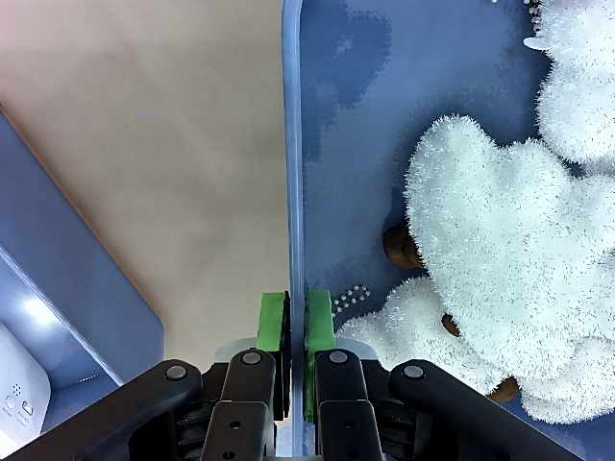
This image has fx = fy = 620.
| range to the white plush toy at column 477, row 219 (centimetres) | 20.8 |
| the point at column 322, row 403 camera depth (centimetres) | 13.6 |
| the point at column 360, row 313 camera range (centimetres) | 28.5 |
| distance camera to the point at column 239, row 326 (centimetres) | 47.0 |
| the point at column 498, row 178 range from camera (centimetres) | 20.7 |
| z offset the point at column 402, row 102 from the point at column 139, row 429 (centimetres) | 6.9 |
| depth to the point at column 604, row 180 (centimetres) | 20.4 |
